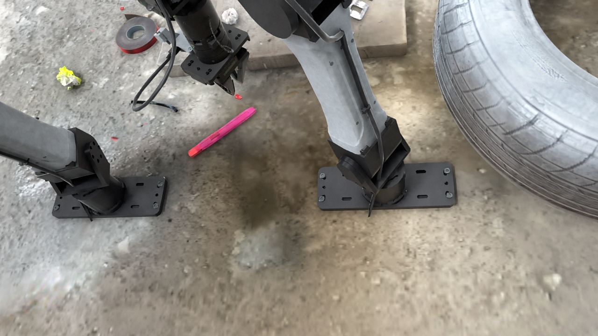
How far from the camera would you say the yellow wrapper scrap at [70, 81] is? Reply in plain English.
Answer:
94.2 cm, roughly.
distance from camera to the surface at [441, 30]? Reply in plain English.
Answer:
66.5 cm or so.
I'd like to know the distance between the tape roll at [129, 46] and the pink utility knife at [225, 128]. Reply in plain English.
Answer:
Straight line: 30.3 cm.
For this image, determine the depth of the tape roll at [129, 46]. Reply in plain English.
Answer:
Looks like 96.2 cm.
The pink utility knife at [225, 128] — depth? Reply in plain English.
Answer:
Looks like 83.3 cm.
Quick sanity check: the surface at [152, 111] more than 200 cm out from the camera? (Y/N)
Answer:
N.
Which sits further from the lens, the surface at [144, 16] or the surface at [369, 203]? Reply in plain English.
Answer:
I think the surface at [144, 16].
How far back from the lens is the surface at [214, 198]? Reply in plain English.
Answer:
78.1 cm, roughly.
